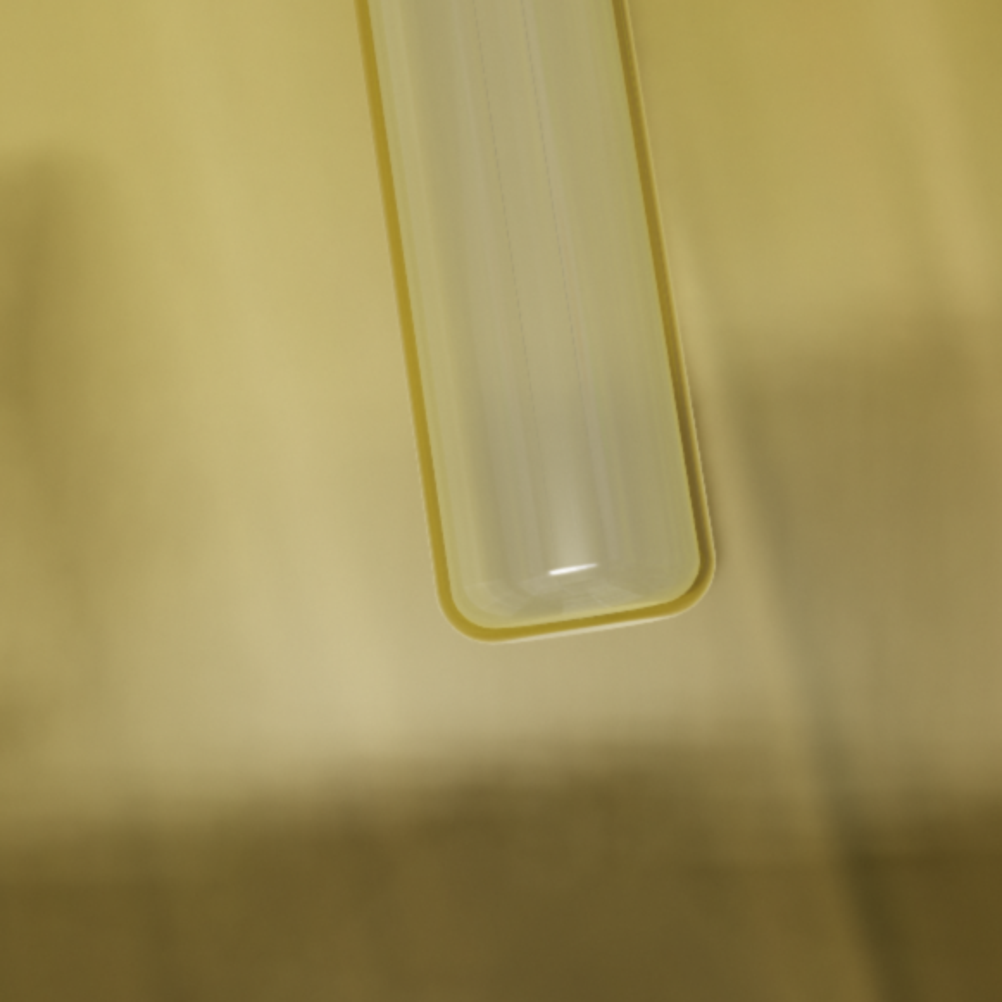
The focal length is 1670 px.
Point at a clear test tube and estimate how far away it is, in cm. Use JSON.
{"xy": [587, 513], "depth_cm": 10.7}
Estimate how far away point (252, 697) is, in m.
0.12
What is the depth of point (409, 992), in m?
0.12
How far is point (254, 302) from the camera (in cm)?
12.9
